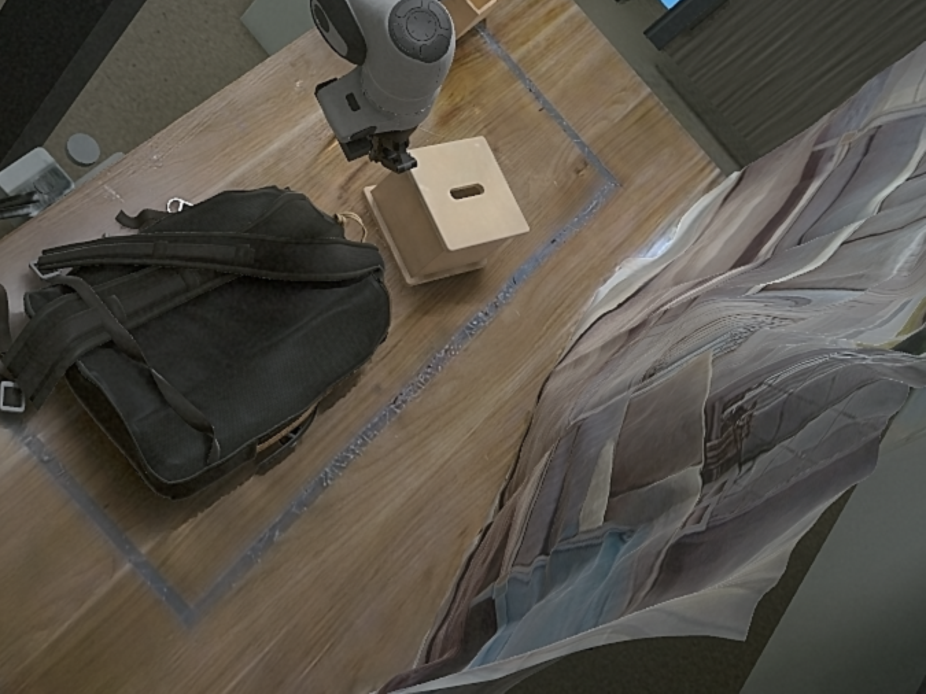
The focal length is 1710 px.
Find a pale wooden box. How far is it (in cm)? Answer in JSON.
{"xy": [441, 247], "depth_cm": 222.8}
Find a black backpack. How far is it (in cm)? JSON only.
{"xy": [238, 346], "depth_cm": 204.0}
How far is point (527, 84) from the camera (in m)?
2.591
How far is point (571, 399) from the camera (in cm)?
206.7
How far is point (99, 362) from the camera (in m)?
1.910
